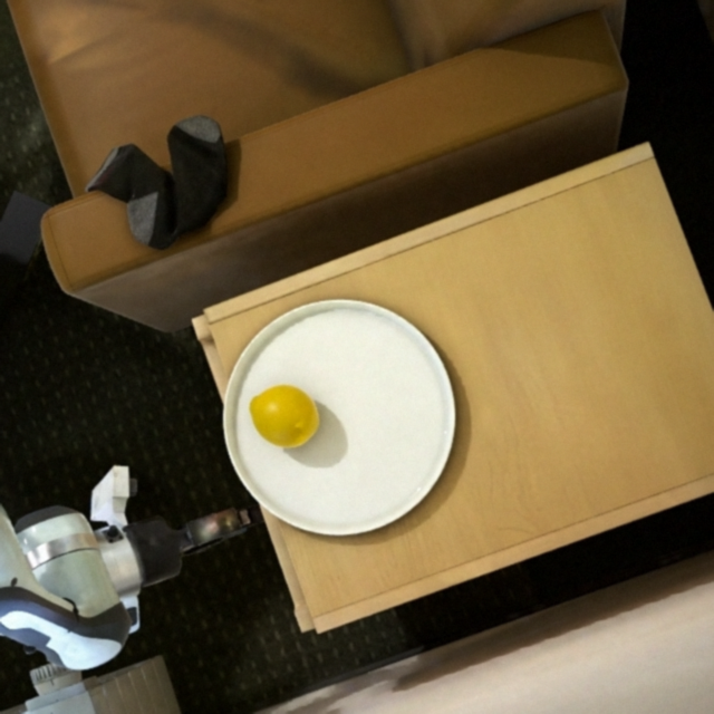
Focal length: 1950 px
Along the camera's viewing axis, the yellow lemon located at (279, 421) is 7.1 feet out.
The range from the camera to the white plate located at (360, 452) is 7.2 feet.
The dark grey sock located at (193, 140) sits 7.5 feet from the camera.
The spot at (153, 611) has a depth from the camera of 9.7 feet.
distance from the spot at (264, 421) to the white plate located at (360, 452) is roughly 0.4 feet
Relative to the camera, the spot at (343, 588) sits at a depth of 7.2 feet.
